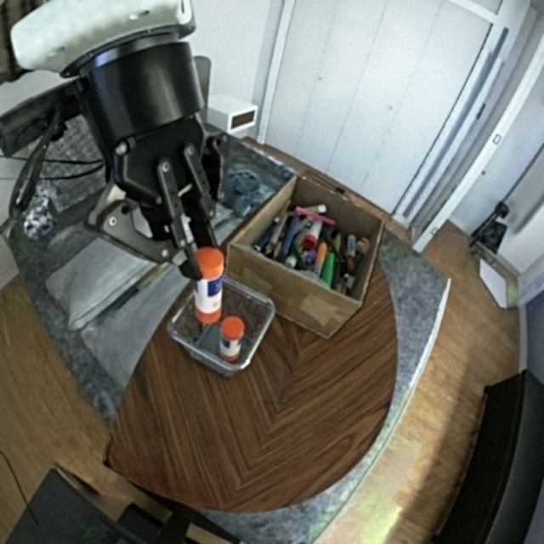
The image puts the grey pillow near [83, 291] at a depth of 27 inches.
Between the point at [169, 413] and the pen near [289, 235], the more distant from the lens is the pen near [289, 235].
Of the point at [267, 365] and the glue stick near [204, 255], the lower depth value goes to the glue stick near [204, 255].
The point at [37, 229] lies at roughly 38 inches from the camera.
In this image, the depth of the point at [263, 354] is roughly 15 inches.
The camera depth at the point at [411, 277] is 50 inches.
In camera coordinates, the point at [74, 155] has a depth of 36 inches.
